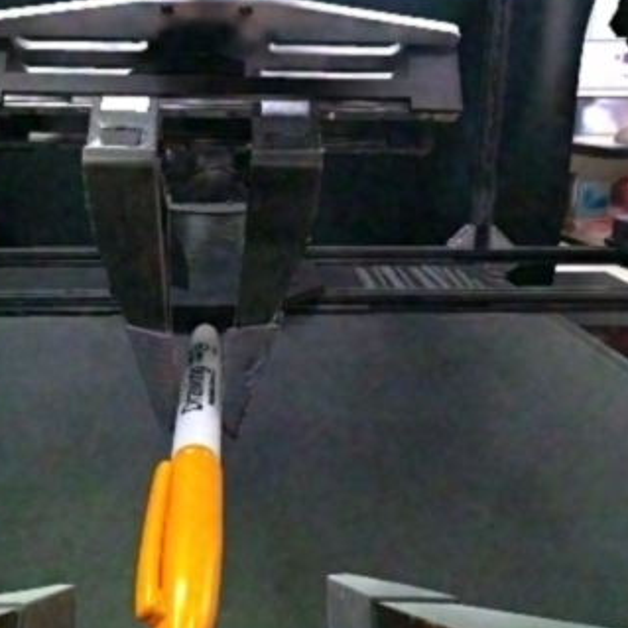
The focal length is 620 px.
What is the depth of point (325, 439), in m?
0.370
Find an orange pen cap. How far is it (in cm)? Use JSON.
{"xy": [188, 627], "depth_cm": 9.9}
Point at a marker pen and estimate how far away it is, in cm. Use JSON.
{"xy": [201, 426], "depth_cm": 15.5}
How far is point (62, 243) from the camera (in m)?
0.803
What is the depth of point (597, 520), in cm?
30.0
